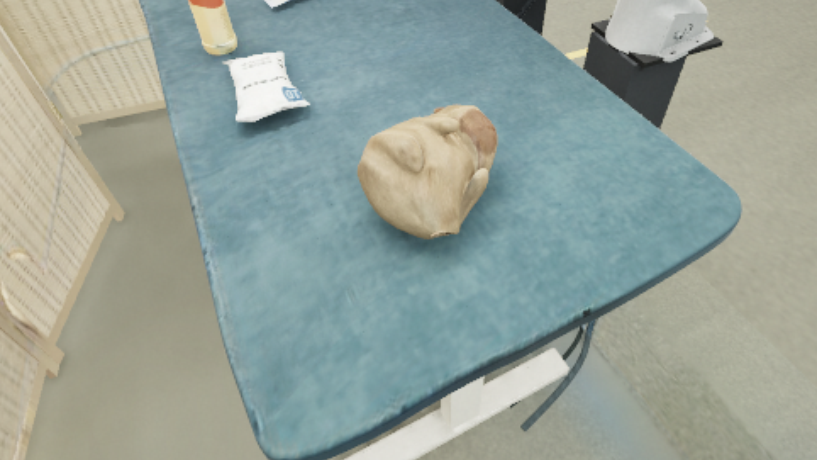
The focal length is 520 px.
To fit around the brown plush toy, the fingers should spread 156mm.
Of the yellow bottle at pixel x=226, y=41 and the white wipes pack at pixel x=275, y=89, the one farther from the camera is the yellow bottle.
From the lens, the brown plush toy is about 618mm away.
